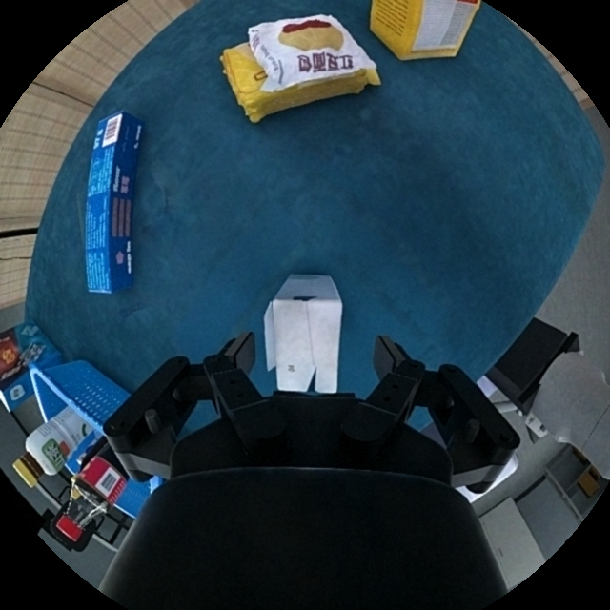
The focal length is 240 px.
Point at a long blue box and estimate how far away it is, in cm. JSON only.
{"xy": [107, 178], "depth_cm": 17.7}
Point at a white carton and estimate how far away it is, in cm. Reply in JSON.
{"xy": [308, 312], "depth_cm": 14.0}
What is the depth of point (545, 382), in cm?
24.7
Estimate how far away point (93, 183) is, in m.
0.178
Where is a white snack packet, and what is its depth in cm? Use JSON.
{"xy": [304, 51], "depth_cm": 11.5}
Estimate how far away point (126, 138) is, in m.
0.178
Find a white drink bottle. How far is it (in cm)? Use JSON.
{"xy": [70, 436], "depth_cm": 19.3}
